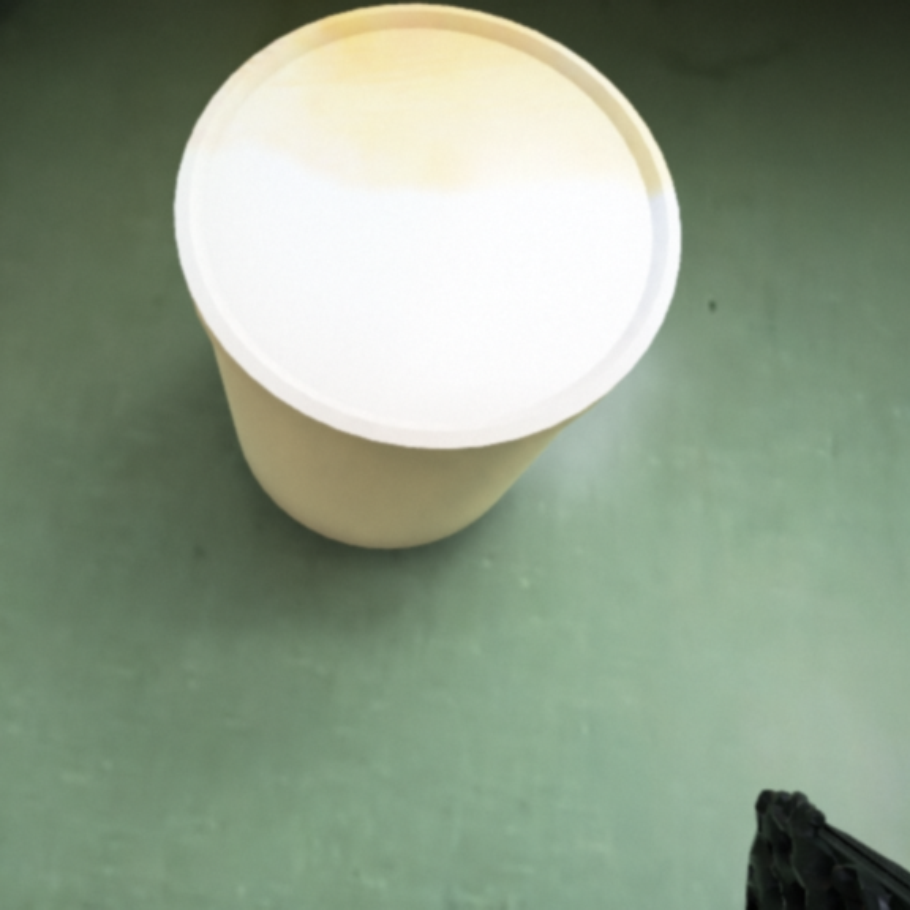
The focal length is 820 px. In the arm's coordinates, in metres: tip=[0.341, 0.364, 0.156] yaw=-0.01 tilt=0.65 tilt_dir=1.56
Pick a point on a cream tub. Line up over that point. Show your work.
Cream tub: pixel (376, 245)
Where the gripper would land: (337, 748)
Offset right in the picture ≈ 0.001 m
Offset up in the picture ≈ 0.084 m
Picture right, in the arm's axes = (cos(yaw), sin(yaw)) = (cos(-0.01), sin(-0.01)) = (1.000, -0.010)
Picture up, in the arm's axes = (-sin(yaw), cos(yaw)) = (0.010, 1.000)
Move = offset right × picture right + offset up × picture up = 0.001 × (1.000, -0.010) + 0.084 × (0.010, 1.000) = (0.002, 0.084) m
New position = tip + move = (0.341, 0.364) + (0.002, 0.084) = (0.343, 0.448) m
Length of the move = √(0.002² + 0.084²) = 0.084 m
Lined up before the move (within 0.02 m)? 0.084 ≥ 0.02, so no
